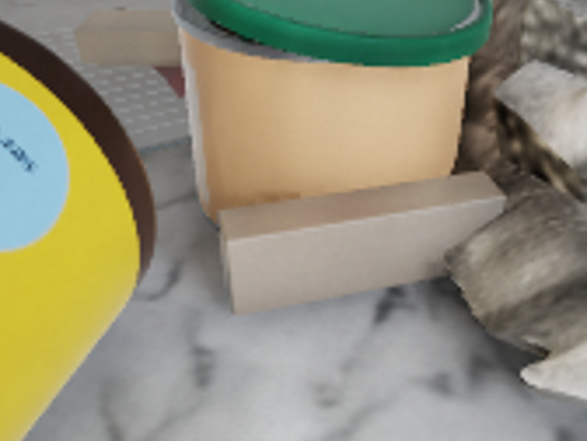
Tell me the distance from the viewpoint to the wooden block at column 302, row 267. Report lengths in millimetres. 182
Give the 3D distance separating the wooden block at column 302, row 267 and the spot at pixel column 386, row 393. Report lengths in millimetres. 39
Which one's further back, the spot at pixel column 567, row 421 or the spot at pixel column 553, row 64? spot at pixel column 553, row 64
